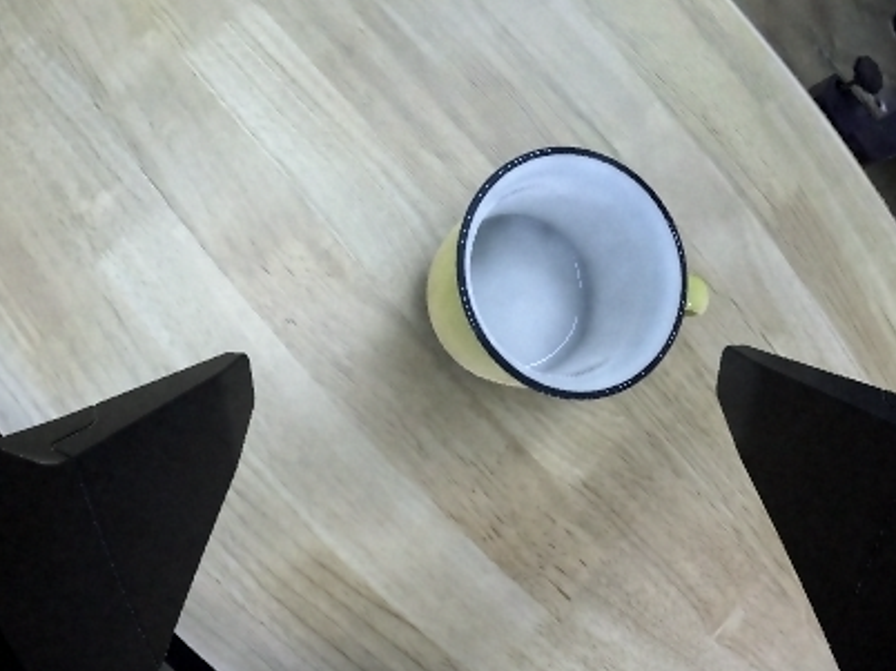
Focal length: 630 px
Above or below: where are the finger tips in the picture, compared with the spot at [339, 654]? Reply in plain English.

In the picture, the finger tips are above the spot at [339, 654].

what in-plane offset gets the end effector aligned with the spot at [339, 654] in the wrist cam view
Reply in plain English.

To face the spot at [339, 654] head-on, the hand should translate 0.063 m left and 0.203 m down.

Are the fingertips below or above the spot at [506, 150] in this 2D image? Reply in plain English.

In the 2D image, the fingertips are below the spot at [506, 150].

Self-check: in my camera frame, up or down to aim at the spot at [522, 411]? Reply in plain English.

To point straight at the spot at [522, 411], the robot's hand shifts in its camera picture down.

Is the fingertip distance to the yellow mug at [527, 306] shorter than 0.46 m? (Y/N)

Y

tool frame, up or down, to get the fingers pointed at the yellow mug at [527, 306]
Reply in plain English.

In the gripper frame, the vertical direction toward the yellow mug at [527, 306] is down.

